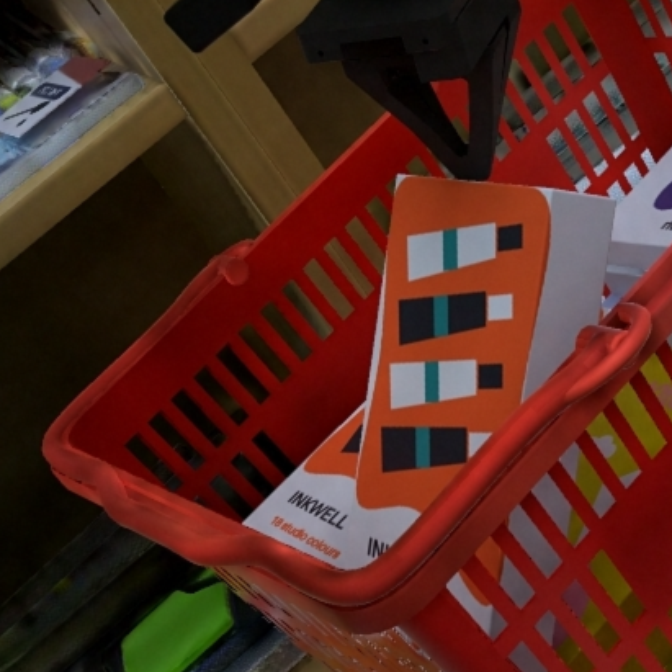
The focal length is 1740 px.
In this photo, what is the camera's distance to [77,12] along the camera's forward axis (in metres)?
1.112

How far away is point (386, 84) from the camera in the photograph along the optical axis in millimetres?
717

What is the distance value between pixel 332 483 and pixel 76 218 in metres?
0.506

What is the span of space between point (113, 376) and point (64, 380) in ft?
1.568

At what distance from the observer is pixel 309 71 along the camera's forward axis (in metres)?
1.376

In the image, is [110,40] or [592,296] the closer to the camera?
[592,296]

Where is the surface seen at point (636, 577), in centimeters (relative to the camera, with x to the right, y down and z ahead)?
(12.3, 9.9, 71.4)

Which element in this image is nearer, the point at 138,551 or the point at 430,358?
the point at 430,358

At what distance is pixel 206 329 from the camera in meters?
0.914

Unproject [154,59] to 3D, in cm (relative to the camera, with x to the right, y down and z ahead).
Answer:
(-10.7, -16.3, 102.7)

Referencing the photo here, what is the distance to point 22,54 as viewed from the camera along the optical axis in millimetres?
1190

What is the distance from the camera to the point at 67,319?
134.9 cm

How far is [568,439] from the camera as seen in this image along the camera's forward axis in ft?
2.160

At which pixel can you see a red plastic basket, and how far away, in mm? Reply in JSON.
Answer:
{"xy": [409, 584], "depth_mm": 629}

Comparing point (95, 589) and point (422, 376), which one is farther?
point (95, 589)

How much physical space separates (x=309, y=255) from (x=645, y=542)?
0.973 ft

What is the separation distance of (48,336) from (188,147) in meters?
0.281

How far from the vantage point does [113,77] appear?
106.7 centimetres
